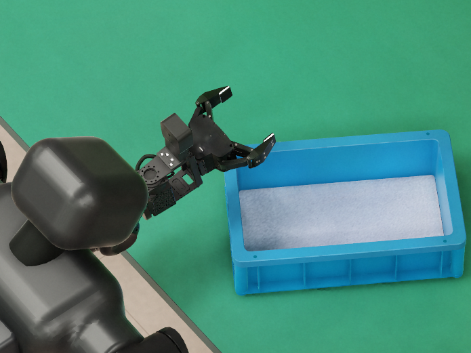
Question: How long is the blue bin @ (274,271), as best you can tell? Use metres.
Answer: About 0.38 m

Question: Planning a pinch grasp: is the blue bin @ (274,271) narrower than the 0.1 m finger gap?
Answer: No

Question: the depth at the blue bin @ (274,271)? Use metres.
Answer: About 4.32 m

